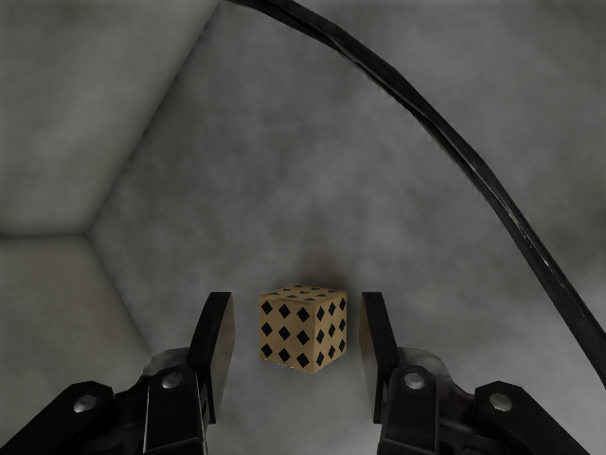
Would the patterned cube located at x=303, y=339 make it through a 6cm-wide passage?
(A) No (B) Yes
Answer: B
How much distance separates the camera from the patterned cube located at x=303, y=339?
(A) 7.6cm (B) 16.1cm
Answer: B
